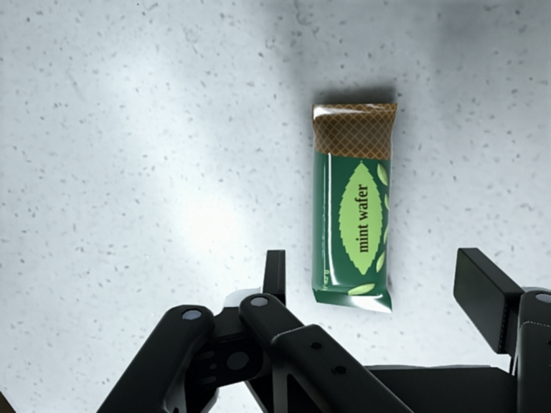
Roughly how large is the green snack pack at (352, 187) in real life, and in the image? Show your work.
Real span ~ 12.2 cm
Endpoints: (349, 306), (355, 104)
Span in pixels = sqrt((355 - 349)**2 + (306 - 104)**2) = 202 px
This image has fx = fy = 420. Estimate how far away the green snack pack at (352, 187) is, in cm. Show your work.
Depth = focal length * real span / span in pixels = 420 * 12.2 / 202 = 25.4 cm
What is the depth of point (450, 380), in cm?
9.1
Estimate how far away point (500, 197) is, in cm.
24.8
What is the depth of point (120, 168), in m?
0.250
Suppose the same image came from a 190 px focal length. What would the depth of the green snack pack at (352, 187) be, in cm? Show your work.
Depth = focal length * real span / span in pixels = 190 * 12.2 / 202 = 11.5 cm
